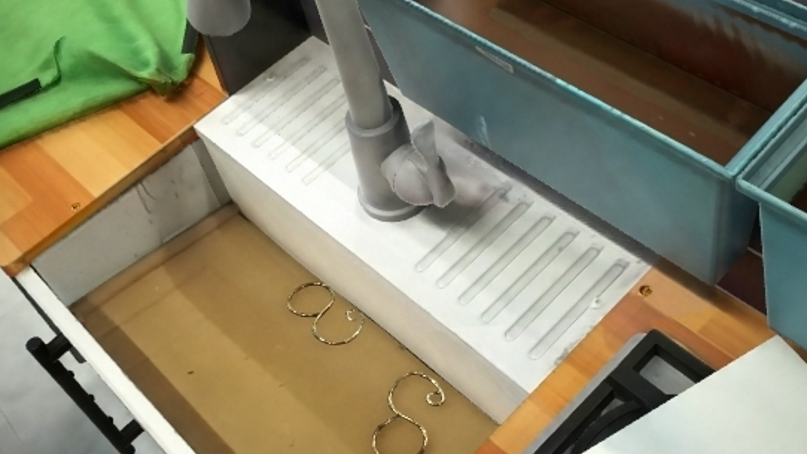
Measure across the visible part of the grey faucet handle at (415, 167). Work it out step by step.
Physical size ≈ 2.9 cm
Edges: (396, 174), (443, 159)
Size in the image = √((443 − 396)² + (174 − 159)²) = 49 px
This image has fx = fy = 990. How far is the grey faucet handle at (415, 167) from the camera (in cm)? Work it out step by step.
Depth = focal length × physical size / size in the image = 990 × 2.9 / 49 = 58.6 cm
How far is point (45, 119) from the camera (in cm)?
73.2
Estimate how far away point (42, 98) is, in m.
0.752
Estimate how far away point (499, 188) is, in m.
0.628
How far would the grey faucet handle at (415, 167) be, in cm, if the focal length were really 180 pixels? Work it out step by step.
Depth = focal length × physical size / size in the image = 180 × 2.9 / 49 = 10.7 cm
